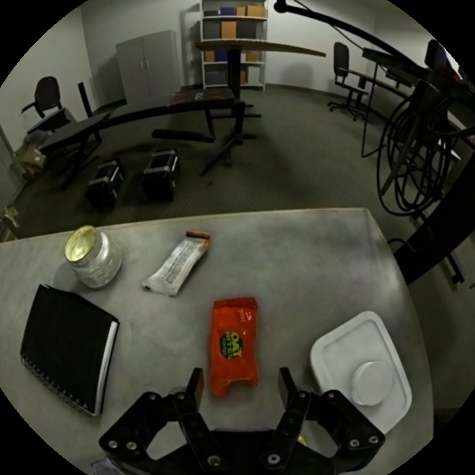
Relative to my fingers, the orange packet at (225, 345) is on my left.
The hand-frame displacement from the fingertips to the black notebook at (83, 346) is 7.5 inches left, 0.5 inches down and 0.6 inches forward.
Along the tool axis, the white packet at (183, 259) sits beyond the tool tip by 3.7 inches.
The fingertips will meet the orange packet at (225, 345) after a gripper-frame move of 0.6 inches left, 0.5 inches up and 1.3 inches forward.
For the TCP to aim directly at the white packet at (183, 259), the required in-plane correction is 2.8 inches left and 3.8 inches up.
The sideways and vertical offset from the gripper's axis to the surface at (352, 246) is 7.1 inches right and 4.5 inches up.
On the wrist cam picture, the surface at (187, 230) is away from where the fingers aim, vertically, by 5.5 inches up.
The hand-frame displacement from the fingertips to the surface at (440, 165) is 13.0 inches right, 9.4 inches up and 0.6 inches forward.
